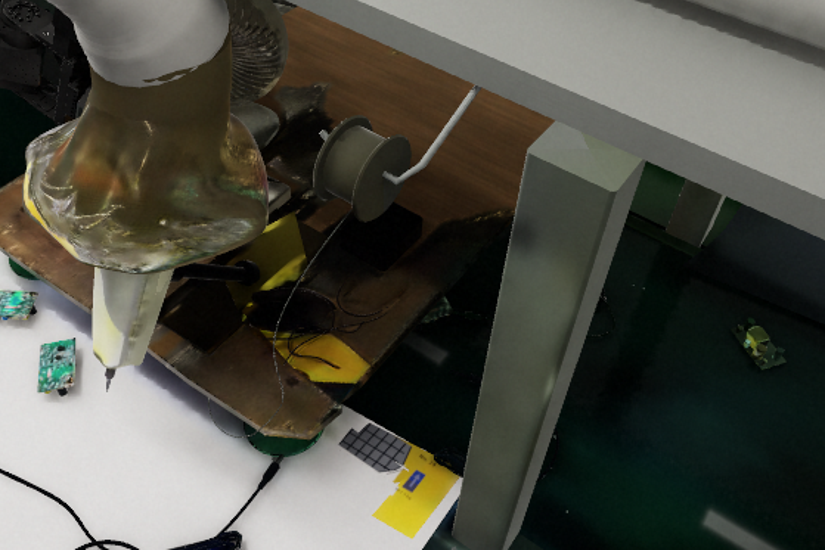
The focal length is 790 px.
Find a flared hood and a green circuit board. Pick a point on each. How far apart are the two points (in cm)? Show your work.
Flared hood: at (205, 199), depth ≈ 55.3 cm
Green circuit board: at (18, 308), depth ≈ 81.6 cm
Offset across the image ≈ 29.0 cm
Depth offset = 81.6 − 55.3 = 26.3 cm
Straight-line distance = √(offset across the image² + depth offset²) = √(29.0² + 26.3²) = 39.1 cm
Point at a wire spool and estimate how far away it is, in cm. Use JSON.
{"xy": [347, 177], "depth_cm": 42.9}
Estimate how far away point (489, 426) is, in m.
0.551
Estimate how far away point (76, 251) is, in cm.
54.0
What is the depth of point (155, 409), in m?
0.764
